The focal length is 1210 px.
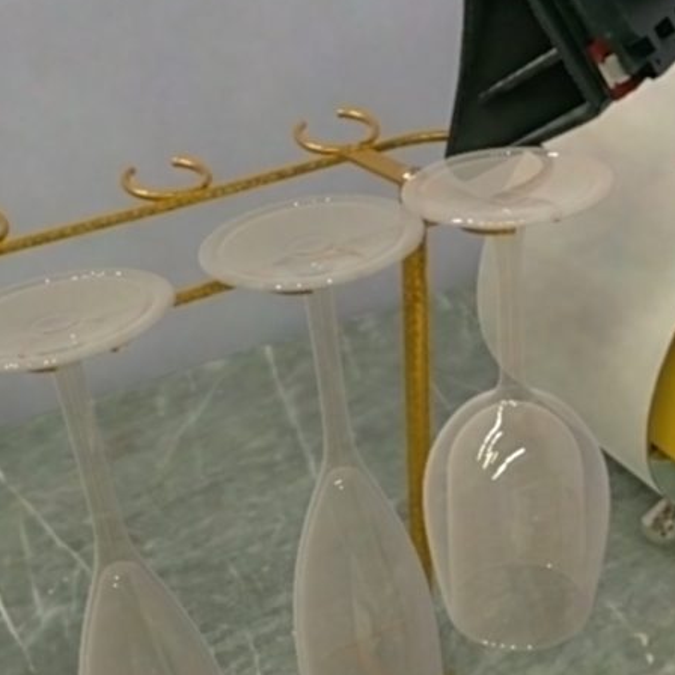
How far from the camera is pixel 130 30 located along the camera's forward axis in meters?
0.796

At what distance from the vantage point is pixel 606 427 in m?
0.726

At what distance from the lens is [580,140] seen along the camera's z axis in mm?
736

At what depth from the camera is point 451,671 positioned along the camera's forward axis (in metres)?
0.683

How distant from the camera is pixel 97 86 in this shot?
802 millimetres

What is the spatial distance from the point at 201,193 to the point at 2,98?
1.218 feet

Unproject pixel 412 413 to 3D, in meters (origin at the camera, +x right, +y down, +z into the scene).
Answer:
(0.030, 0.032, 0.495)

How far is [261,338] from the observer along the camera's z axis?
3.203 feet

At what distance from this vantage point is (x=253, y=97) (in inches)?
34.10

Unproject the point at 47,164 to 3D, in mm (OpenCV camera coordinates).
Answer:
(-193, -113, 810)

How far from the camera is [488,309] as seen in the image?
0.788 meters

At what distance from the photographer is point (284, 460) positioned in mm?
844

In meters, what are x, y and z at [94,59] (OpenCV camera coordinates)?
(-0.157, -0.177, 0.792)
